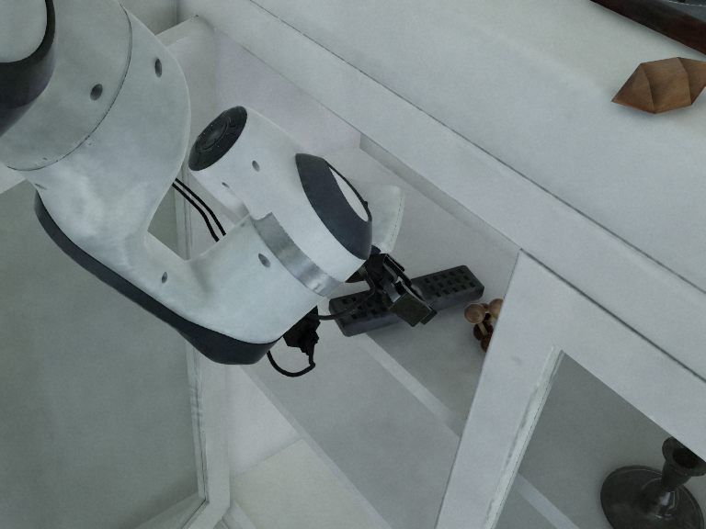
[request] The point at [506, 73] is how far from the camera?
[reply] Approximately 51.9 centimeters
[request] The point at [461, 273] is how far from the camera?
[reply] Approximately 92.9 centimeters
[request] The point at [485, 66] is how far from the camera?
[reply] Approximately 53.1 centimeters
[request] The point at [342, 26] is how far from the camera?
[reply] Approximately 63.9 centimeters
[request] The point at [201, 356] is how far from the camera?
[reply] Approximately 111.5 centimeters
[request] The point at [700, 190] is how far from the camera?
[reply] Approximately 43.7 centimeters
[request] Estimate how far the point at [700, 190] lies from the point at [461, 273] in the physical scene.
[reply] Approximately 49.9 centimeters
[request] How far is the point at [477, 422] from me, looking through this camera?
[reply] Approximately 69.0 centimeters
